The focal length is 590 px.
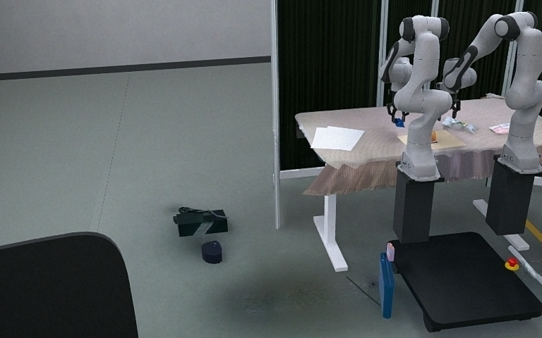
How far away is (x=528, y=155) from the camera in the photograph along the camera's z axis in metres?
2.745

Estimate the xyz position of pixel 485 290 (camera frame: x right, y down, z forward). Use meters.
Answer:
(1.065, 0.603, 2.911)

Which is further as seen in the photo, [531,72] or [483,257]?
[483,257]

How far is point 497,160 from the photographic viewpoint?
2.889 metres

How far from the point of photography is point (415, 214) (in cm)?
286.7

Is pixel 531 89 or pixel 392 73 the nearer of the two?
pixel 531 89

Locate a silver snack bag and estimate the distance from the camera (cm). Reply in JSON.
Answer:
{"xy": [453, 122], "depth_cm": 328.2}

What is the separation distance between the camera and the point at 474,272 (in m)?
3.049

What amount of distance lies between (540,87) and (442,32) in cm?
53.2

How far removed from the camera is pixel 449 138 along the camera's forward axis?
3164 millimetres

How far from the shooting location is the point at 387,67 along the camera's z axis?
9.696 feet

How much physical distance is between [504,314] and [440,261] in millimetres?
474

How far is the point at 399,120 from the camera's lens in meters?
3.145

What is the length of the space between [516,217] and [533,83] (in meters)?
0.700

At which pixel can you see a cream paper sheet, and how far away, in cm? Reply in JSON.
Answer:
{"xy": [447, 142], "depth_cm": 311.4}

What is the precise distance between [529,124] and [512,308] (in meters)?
0.870

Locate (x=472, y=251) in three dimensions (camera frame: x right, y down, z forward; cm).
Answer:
(110.3, 45.4, 321.6)

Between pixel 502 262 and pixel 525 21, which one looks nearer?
pixel 525 21

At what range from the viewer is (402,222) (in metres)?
2.883

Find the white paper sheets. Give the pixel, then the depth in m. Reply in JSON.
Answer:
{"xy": [334, 138], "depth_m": 3.203}
